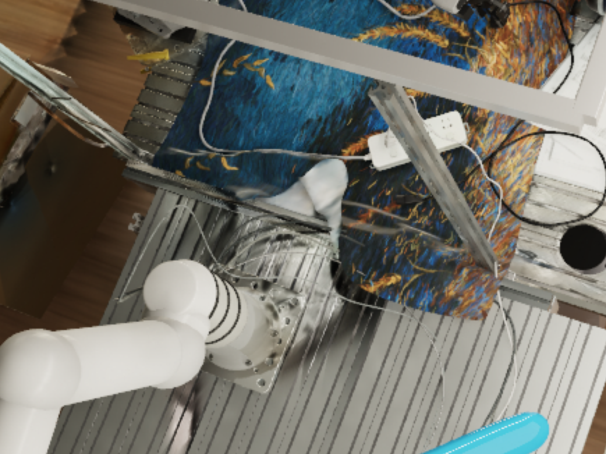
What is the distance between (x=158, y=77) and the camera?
2635mm

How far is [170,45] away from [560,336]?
3.731ft

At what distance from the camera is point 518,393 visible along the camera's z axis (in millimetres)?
2135

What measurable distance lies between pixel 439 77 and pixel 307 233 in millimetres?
1090

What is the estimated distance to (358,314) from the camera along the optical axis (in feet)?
7.446

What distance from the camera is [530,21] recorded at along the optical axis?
2.418 m

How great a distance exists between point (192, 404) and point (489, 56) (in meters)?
0.977

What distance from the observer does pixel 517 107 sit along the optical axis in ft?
4.102

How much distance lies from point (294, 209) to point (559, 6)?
726mm

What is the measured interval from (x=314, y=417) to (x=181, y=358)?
0.419m

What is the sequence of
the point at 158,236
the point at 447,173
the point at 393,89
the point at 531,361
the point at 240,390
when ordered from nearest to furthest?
the point at 393,89, the point at 447,173, the point at 531,361, the point at 240,390, the point at 158,236

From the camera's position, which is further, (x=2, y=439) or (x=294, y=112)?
(x=294, y=112)

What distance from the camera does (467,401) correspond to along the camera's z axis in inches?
84.98

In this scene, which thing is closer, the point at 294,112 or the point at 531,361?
the point at 531,361

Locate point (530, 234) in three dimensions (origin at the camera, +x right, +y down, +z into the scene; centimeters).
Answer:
(46.9, 1.6, 229.0)

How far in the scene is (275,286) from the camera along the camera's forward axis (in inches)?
91.32

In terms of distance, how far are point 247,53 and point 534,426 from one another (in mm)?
1222

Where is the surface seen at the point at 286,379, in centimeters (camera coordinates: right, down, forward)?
(-3.4, 30.9, 227.4)

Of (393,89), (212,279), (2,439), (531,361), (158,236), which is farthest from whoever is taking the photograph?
(158,236)

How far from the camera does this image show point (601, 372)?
2.102m

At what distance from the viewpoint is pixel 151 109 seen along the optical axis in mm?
2616

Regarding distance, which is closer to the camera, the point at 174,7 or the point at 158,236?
the point at 174,7

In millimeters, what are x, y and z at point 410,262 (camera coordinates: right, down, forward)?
(216, 72, 2251)
